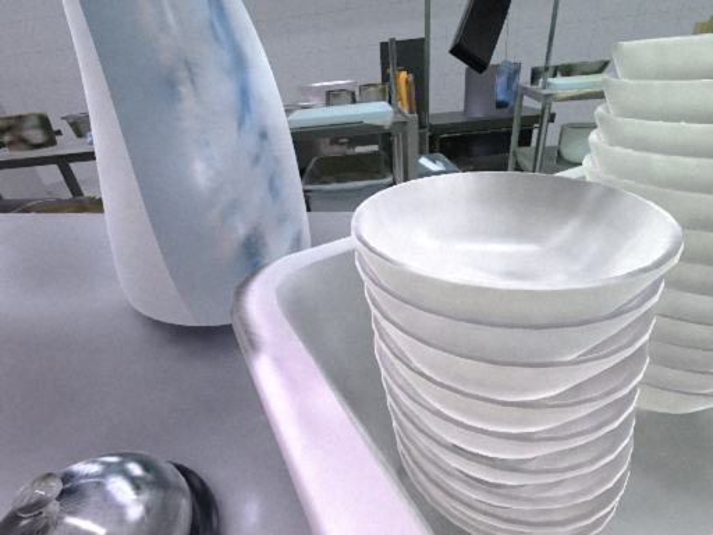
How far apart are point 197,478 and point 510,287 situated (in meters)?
0.167

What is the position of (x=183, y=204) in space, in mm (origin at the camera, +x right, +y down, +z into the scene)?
(-94, -34, 195)

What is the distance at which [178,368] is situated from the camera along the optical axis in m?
0.239

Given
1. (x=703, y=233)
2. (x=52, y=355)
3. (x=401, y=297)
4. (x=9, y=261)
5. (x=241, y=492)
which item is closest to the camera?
(x=401, y=297)

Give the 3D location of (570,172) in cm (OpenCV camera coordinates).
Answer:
(12.1, -5.4, 20.3)

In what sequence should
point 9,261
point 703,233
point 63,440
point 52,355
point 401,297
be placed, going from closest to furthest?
point 401,297 < point 703,233 < point 63,440 < point 52,355 < point 9,261

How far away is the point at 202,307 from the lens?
0.239m

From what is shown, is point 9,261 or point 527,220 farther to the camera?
point 9,261

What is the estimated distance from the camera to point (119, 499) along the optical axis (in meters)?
0.124

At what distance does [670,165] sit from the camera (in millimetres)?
104

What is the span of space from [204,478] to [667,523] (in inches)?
7.64

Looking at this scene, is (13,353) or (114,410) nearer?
(114,410)

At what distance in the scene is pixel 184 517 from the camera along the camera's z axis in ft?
0.445

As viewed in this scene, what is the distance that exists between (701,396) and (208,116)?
24.4 cm

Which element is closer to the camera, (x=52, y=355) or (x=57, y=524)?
(x=57, y=524)

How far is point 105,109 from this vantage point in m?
0.179

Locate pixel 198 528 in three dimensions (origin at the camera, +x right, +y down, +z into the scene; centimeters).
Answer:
(-6.2, 10.3, 14.1)

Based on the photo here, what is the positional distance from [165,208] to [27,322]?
221 millimetres

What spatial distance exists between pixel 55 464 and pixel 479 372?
0.226m

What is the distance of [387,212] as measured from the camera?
0.370ft

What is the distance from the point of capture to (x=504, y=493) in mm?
90

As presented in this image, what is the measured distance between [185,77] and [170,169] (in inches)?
1.80

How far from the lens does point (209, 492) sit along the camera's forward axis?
0.519 feet
